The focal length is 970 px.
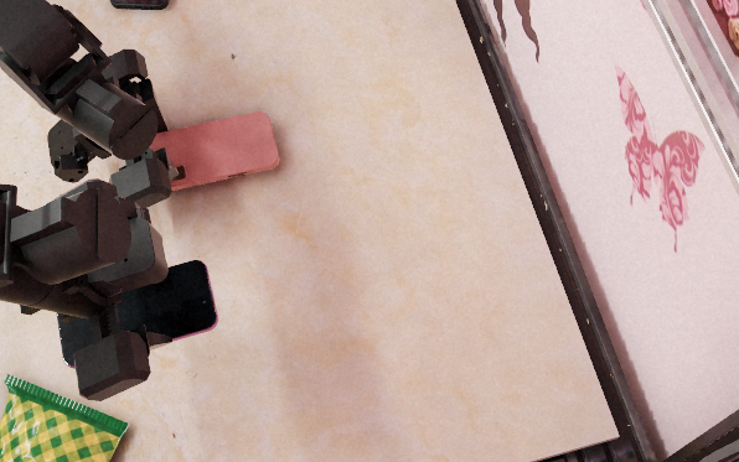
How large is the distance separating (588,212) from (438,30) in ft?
0.997

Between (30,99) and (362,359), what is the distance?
51.9 centimetres

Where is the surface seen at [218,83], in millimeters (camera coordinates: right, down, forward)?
(-183, -179, 1183)

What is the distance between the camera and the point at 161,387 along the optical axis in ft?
3.372

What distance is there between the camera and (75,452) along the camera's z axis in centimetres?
97.2

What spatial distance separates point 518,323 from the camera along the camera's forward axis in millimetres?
1054

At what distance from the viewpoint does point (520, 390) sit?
3.356ft

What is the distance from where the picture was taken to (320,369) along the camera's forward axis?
3.393 ft

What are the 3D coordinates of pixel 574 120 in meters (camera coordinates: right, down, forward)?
(0.229, -0.123, 1.086)

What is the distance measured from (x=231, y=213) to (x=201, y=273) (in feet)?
0.682

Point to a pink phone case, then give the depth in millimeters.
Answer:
(201, 150), 1121 millimeters

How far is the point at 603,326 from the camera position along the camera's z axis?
106.4cm

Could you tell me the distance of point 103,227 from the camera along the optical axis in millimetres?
704

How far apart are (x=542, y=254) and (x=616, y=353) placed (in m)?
0.144

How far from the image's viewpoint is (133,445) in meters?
1.003
